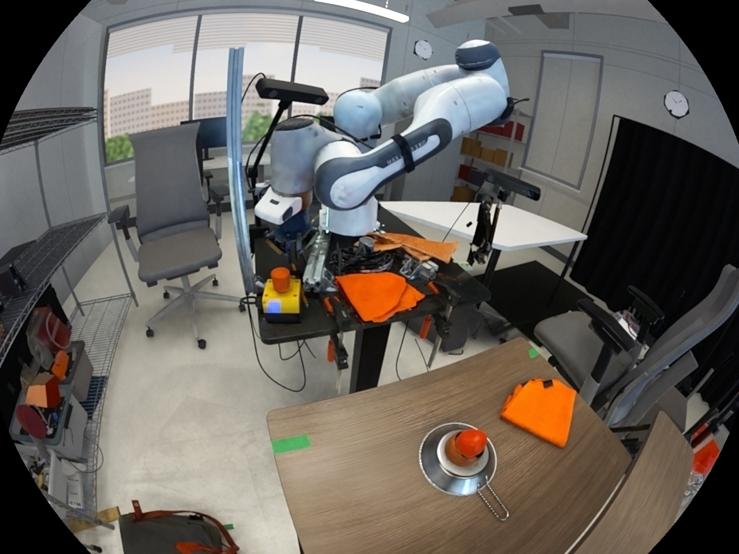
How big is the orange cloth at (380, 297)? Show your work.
Physical size ≈ 18.4 cm
Endpoints: (345, 299), (424, 295)
Apparent size = √((424 − 345)² + (299 − 295)²) = 79 px
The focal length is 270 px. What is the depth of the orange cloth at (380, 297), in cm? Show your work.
Depth = focal length × physical size ÷ apparent size = 270 × 18.4 ÷ 79 = 62.9 cm
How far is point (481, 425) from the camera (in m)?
0.41
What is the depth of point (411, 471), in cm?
33.1
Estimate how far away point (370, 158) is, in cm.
39.3
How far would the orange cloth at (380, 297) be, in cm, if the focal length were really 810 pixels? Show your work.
Depth = focal length × physical size ÷ apparent size = 810 × 18.4 ÷ 79 = 188.7 cm
